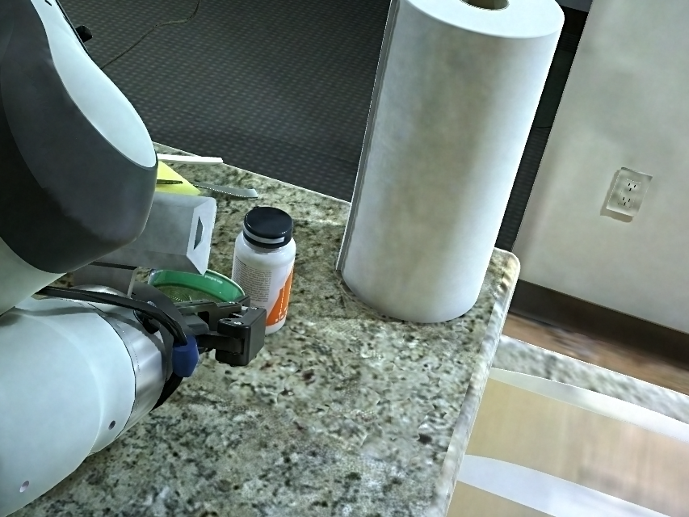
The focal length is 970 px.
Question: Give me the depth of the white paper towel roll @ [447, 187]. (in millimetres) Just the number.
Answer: 783

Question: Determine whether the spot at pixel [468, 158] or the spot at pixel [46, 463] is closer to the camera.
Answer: spot at pixel [46, 463]

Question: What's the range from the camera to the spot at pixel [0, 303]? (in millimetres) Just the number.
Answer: 442

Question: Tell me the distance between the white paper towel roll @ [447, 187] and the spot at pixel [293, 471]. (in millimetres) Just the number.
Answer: 255

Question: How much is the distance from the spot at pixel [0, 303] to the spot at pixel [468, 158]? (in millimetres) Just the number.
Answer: 425

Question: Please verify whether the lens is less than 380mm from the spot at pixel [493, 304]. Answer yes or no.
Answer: no

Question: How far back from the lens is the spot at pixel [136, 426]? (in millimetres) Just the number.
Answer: 728

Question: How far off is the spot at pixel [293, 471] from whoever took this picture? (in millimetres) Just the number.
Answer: 718

